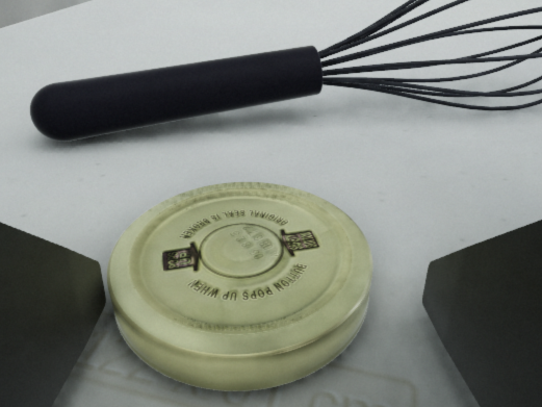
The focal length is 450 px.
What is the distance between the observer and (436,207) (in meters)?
0.148

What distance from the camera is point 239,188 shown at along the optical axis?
0.445 feet

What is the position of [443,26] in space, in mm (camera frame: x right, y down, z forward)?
(138, -142, 360)

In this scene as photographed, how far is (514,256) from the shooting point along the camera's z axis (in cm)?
7.0

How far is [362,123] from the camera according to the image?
0.667 ft

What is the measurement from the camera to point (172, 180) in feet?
0.532

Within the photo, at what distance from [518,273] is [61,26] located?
404 mm

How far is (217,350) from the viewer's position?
8.8 cm

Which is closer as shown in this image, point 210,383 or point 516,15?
point 210,383

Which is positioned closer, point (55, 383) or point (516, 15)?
point (55, 383)

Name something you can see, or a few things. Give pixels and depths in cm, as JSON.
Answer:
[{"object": "whisk", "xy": [118, 106], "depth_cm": 17.6}, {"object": "gold jar lid", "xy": [213, 291], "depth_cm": 10.2}]

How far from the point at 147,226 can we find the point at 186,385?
4.4 cm

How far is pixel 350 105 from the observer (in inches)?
8.70

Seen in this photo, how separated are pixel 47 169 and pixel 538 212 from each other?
17.3cm

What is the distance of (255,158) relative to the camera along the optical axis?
17.6 centimetres

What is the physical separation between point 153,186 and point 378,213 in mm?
78

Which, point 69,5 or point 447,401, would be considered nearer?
point 447,401

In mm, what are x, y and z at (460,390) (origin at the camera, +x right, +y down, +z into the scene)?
(38, 38, 94)
